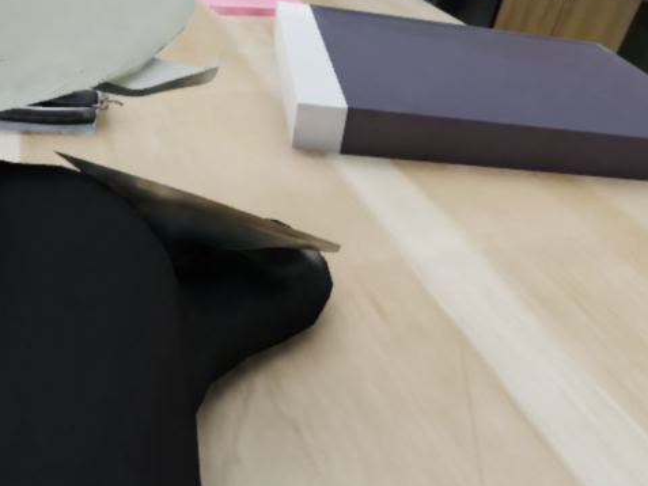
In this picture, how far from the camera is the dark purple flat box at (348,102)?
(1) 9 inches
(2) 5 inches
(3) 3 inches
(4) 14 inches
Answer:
(1) 9 inches
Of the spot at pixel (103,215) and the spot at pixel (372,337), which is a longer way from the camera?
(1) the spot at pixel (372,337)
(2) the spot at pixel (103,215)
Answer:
(1) the spot at pixel (372,337)
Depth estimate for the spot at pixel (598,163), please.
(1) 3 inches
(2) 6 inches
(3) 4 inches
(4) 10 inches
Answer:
(4) 10 inches
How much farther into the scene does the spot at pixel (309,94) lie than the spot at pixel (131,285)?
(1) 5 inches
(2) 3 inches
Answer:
(1) 5 inches
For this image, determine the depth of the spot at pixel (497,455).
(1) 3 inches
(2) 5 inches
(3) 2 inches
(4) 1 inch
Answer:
(2) 5 inches
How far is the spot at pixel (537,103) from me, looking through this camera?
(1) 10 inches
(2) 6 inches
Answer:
(1) 10 inches
